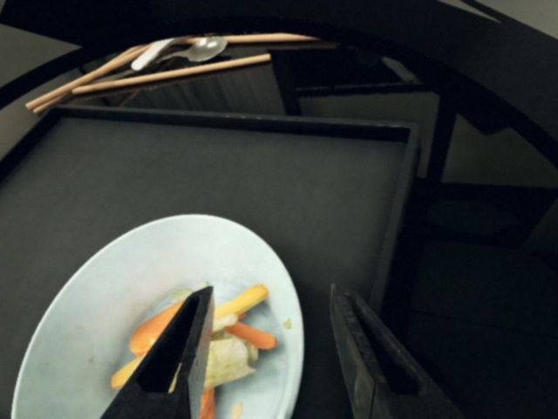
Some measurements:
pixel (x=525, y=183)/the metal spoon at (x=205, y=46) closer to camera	Pixel (x=525, y=183)
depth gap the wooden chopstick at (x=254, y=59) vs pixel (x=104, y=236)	9.0 centimetres
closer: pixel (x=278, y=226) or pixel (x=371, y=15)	Pixel (x=371, y=15)
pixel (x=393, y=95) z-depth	25.1 centimetres
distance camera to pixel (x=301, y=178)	21.7 centimetres
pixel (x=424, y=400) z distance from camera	7.4 centimetres
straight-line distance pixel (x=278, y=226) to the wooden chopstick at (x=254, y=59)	19.3 centimetres
